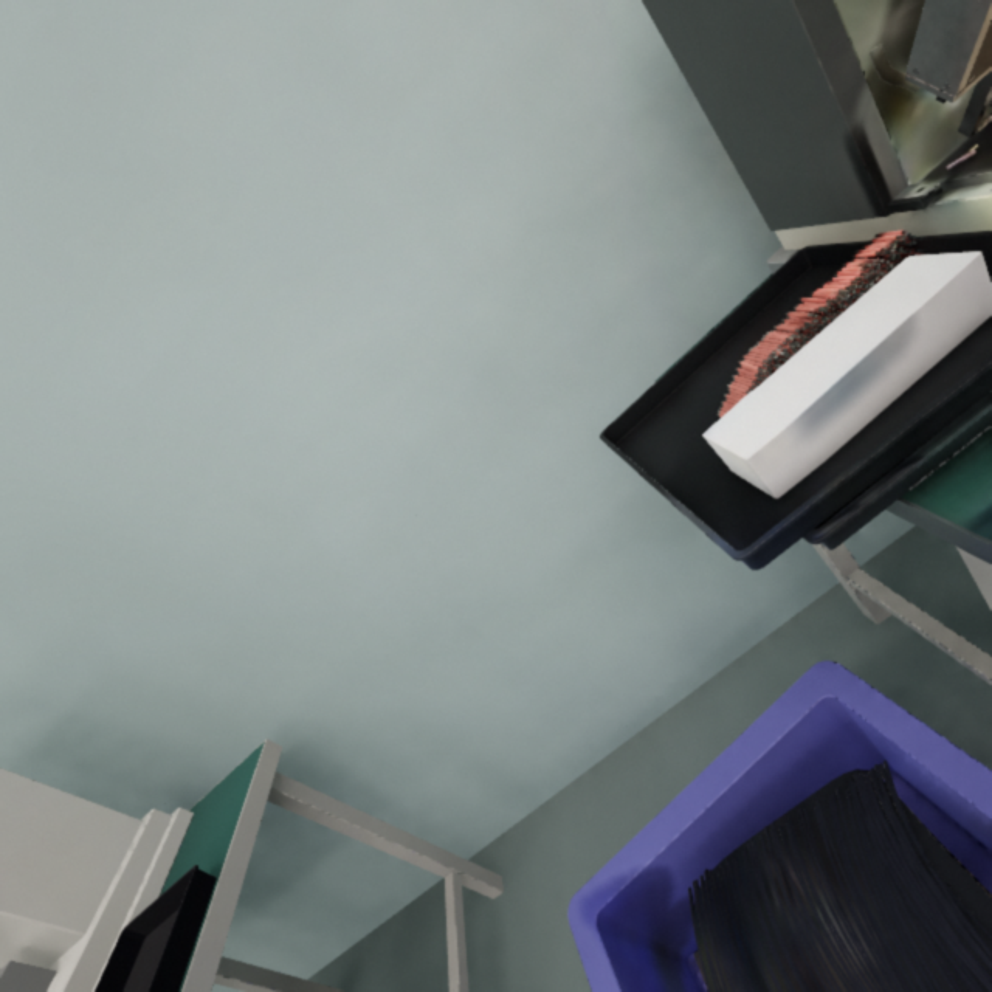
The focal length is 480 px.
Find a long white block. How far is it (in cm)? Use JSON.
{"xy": [918, 320], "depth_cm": 38.4}
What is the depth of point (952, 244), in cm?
45.0
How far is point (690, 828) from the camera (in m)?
0.79
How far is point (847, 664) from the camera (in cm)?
102.1
